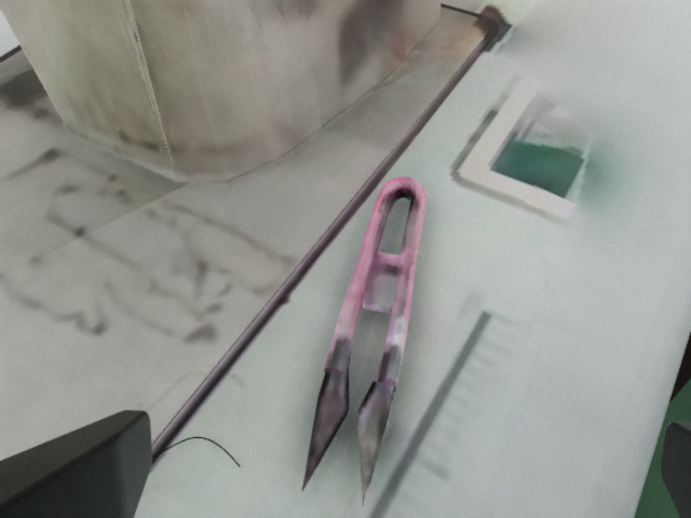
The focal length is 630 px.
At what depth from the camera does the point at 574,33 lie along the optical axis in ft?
0.928

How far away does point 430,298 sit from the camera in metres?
0.192

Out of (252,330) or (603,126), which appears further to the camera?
(603,126)

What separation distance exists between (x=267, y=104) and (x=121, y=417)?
137 millimetres

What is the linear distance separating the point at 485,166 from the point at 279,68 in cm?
8.1

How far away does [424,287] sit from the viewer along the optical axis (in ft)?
0.640

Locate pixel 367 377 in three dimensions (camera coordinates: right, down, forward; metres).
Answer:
(0.006, 0.033, 0.176)

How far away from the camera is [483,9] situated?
0.975 feet

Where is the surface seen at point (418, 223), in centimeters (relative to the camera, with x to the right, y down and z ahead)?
(2.3, -1.1, 20.1)

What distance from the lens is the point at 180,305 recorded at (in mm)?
191

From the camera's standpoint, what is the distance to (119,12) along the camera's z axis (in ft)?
0.568

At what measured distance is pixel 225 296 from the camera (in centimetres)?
19.3

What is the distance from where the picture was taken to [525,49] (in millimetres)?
276

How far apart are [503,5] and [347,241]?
0.538 ft

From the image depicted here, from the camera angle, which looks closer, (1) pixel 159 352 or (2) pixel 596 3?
(1) pixel 159 352

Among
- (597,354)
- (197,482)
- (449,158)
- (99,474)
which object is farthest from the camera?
(449,158)

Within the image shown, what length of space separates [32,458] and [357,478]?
9.3cm
